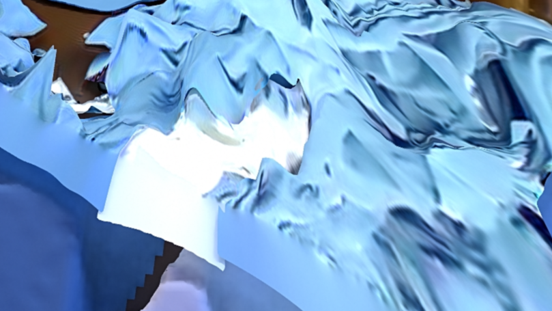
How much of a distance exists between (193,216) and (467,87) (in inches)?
23.13

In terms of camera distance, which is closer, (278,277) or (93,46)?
(278,277)

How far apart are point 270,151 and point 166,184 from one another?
0.673ft

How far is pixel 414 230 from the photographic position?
7.489 ft

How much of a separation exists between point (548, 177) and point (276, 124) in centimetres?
48.6

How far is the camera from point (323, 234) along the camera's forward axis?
2.27 m

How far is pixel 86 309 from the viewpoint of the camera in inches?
91.39

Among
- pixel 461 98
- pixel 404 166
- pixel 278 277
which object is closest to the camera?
pixel 278 277

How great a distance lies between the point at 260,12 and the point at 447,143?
1.408 ft

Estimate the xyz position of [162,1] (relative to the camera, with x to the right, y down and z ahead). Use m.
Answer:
(-0.223, -0.301, 2.741)

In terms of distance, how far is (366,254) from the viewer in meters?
2.25

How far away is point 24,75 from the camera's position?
97.31 inches

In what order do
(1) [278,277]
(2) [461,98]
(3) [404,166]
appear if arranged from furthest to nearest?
(2) [461,98] → (3) [404,166] → (1) [278,277]

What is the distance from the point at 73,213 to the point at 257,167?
32.3 cm

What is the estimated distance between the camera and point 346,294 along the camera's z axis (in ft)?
7.22

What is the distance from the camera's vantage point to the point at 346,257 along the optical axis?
2245 millimetres

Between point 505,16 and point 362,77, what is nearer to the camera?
point 362,77

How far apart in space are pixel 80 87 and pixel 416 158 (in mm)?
664

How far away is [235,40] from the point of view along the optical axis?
2.54 metres

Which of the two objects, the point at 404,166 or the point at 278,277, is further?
the point at 404,166

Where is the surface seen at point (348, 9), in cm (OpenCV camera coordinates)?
(13.6, -27.4, 263.1)

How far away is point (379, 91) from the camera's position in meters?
2.49

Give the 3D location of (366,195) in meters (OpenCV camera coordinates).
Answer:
(0.150, 0.066, 2.321)
